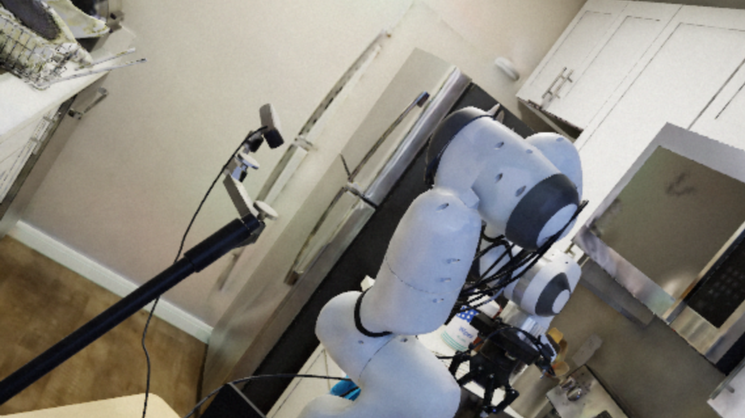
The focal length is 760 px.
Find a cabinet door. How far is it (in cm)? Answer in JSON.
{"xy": [622, 46], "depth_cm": 281.0}
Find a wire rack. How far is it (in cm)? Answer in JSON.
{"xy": [54, 70], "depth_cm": 213.3}
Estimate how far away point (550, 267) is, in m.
1.292
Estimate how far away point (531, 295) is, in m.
1.284
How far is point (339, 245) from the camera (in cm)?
275.1
